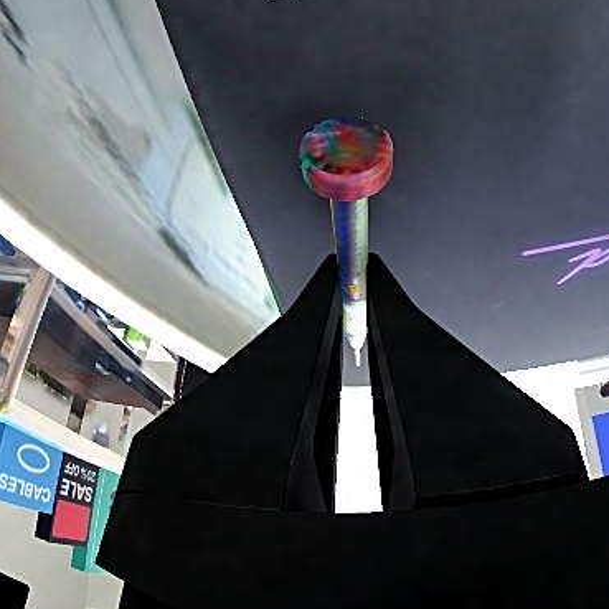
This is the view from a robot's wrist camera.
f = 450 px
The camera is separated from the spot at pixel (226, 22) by 7.5 cm.
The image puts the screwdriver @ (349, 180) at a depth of 6.8 cm.
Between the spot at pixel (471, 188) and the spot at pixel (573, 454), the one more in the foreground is the spot at pixel (573, 454).
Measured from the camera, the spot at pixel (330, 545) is 4.0 cm away.
